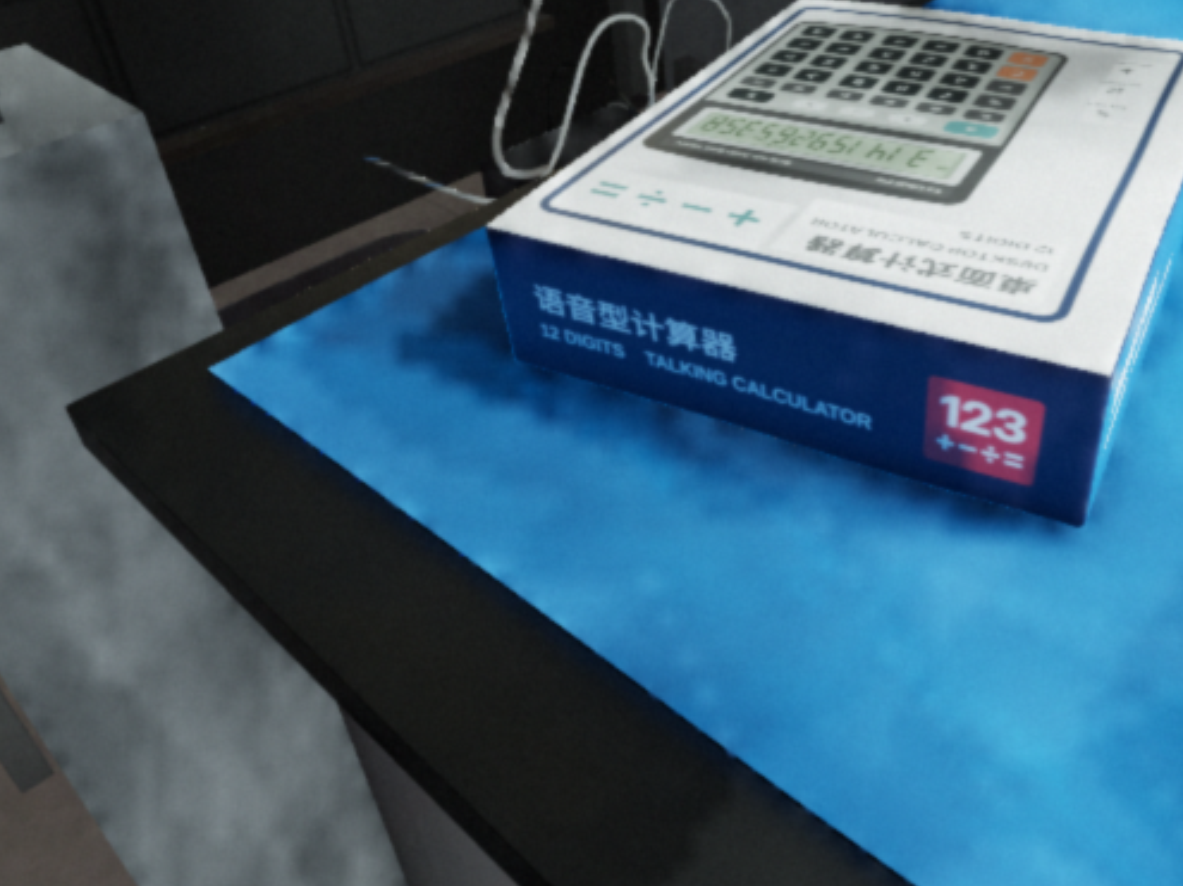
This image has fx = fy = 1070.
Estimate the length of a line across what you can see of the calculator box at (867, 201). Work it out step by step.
True size ~ 13.8 cm
Opposite edges: (621, 127), (1166, 292)
Size in the image = sqrt((1166 - 621)**2 + (292 - 127)**2) = 569 px
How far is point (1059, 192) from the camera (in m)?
0.24
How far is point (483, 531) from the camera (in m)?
0.22
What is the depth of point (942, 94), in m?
0.29
